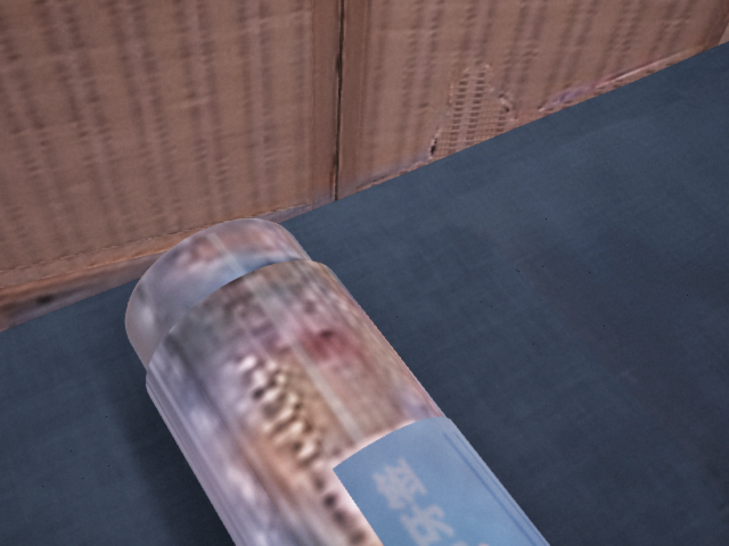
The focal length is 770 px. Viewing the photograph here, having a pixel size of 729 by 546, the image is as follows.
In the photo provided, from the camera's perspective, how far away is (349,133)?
39.56 inches

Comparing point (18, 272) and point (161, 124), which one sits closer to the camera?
point (161, 124)

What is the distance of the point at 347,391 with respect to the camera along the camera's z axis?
152 mm

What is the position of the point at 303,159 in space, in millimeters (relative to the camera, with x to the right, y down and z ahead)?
(-81, -151, 1030)

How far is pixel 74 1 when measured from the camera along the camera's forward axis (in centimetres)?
74.5

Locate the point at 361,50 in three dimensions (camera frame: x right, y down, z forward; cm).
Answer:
(-0.3, -25.9, 90.0)

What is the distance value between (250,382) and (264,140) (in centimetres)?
85.1

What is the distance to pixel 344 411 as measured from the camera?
14.9cm

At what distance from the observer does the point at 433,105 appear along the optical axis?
1003mm

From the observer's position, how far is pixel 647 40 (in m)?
0.977

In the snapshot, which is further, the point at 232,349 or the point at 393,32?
the point at 393,32

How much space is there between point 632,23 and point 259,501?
94.3 centimetres

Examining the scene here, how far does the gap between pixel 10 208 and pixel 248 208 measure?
0.300 metres

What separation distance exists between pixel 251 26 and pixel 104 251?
0.383 meters

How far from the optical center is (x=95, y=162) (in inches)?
35.83

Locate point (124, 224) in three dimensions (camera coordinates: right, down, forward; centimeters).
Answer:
(-31.3, -6.3, 101.0)

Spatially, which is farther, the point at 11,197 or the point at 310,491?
the point at 11,197

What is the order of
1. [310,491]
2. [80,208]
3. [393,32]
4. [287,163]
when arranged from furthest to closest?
[287,163], [80,208], [393,32], [310,491]

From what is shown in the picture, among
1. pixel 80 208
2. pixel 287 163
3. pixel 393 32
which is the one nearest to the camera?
pixel 393 32

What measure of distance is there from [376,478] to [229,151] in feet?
2.850

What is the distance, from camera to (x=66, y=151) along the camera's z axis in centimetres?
88.4

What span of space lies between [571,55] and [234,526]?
928mm

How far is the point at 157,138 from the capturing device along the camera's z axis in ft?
2.999
